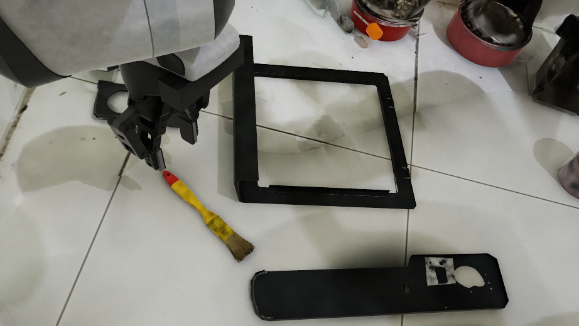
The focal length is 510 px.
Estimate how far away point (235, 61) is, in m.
0.49
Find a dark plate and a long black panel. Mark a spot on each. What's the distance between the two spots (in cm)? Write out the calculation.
Dark plate: pixel (107, 86), depth ≈ 76.2 cm
Long black panel: pixel (282, 286), depth ≈ 64.2 cm
Offset across the image ≈ 37.5 cm
Depth offset = 76.2 − 64.2 = 12.0 cm
Straight-line distance = √(offset across the image² + depth offset²) = √(37.5² + 12.0²) = 39.4 cm
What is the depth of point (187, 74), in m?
0.44
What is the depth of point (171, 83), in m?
0.45
